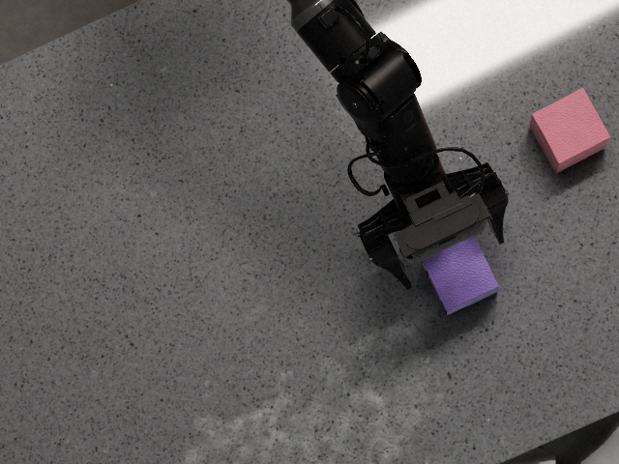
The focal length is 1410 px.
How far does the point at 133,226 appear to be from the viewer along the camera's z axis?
5.156 ft

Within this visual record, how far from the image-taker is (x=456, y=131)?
5.068ft

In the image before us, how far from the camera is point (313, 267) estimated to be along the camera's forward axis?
1543 millimetres

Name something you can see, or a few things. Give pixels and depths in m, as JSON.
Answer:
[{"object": "pink block", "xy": [564, 142], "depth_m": 1.469}]

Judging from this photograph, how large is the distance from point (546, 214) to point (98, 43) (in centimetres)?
54.1

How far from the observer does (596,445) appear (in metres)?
1.597

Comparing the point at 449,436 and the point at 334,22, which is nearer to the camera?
the point at 334,22

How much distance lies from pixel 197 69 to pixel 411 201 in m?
0.367

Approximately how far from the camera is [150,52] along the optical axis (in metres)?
1.595

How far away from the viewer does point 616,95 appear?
1530mm

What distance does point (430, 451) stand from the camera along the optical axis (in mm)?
1504

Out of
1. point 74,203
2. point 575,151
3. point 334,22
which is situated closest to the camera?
point 334,22

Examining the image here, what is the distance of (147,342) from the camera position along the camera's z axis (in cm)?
155.3

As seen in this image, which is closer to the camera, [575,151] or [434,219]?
[434,219]

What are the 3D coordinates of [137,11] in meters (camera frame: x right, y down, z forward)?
(-0.196, -0.252, 1.603)

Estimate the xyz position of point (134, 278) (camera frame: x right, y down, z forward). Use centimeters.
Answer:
(-19.4, 5.2, 156.4)

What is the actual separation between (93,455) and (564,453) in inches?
25.33

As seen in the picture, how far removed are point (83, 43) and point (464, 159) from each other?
45.3 cm
